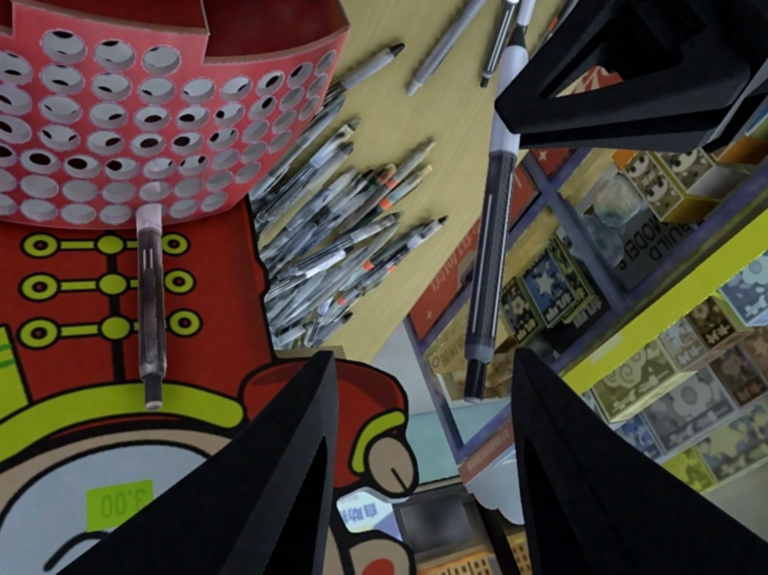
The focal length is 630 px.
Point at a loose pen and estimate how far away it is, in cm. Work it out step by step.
Position in the image: (349, 189)
Endpoints: (315, 223), (374, 169)
Size in the image = sqrt((374 - 315)^2 + (223 - 169)^2) = 80 px
Real size ≈ 8.0 cm
Distance = focal length * real size / size in the image = 630 * 8.0 / 80 = 63.0 cm
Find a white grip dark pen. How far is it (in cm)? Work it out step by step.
Position in the image: (496, 221)
Endpoints: (472, 403), (506, 128)
Size in the image = sqrt((506 - 472)^2 + (403 - 128)^2) = 277 px
Real size ≈ 9.5 cm
Distance = focal length * real size / size in the image = 630 * 9.5 / 277 = 21.6 cm
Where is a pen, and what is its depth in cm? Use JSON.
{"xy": [311, 188], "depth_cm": 55.6}
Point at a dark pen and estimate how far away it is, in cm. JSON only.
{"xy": [150, 330], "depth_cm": 24.9}
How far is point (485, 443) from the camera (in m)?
1.69
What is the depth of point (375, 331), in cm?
85.2
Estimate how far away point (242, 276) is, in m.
0.31
